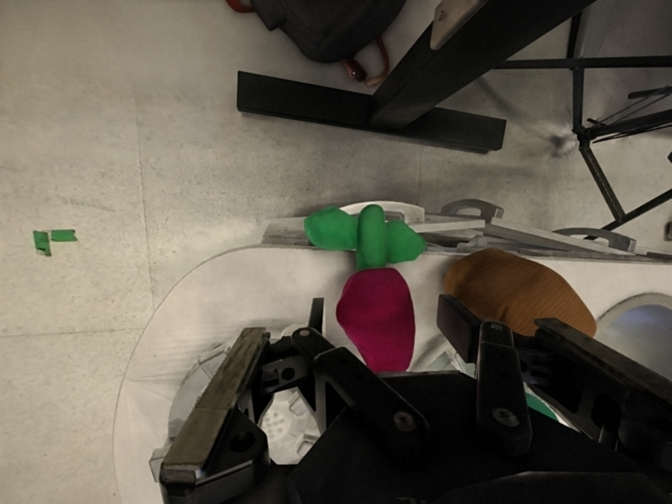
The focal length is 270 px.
[INFO] camera depth of pixel <553, 426>: 73 millimetres
[INFO] extra camera distance pixel <455, 373> compared to pixel <576, 455>: 30 millimetres
[INFO] lens-to-pixel <447, 409> distance: 79 millimetres
